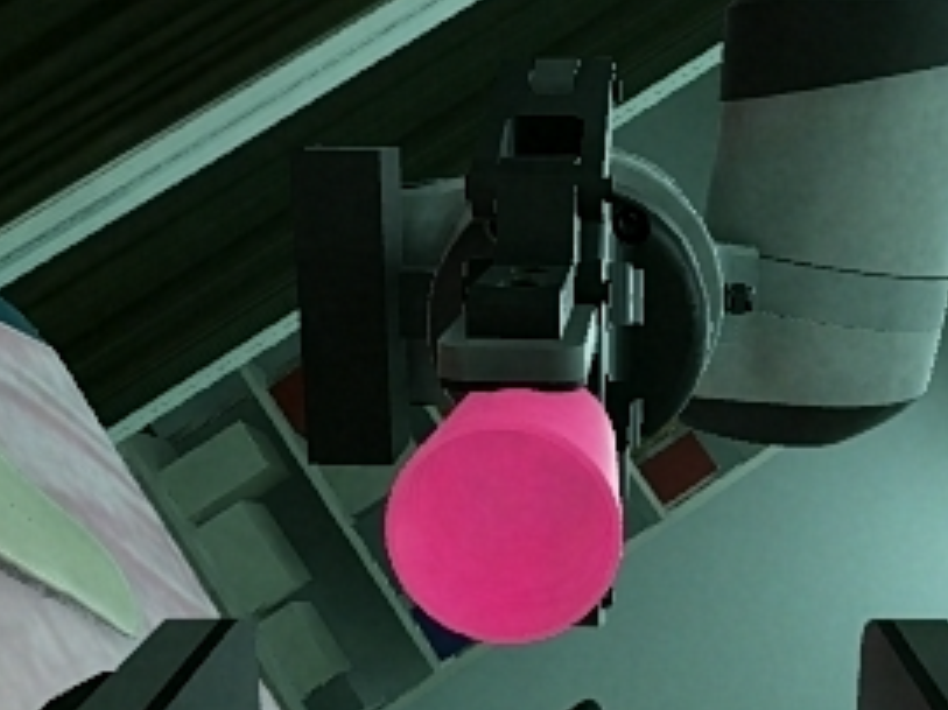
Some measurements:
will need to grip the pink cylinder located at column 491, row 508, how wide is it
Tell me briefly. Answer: The width of the pink cylinder located at column 491, row 508 is 1.2 in.
